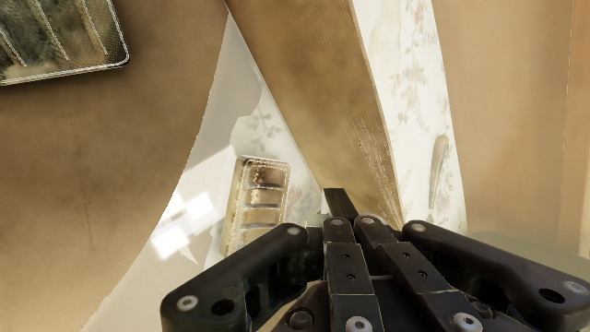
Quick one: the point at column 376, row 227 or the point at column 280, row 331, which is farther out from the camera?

the point at column 376, row 227

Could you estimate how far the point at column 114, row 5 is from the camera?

around 156 mm

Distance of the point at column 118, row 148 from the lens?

around 170 mm

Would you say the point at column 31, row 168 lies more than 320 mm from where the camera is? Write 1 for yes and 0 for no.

0

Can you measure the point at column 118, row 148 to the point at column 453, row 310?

around 169 mm

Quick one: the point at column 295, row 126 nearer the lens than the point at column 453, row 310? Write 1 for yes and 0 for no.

0

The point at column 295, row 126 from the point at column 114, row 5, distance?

around 121 mm

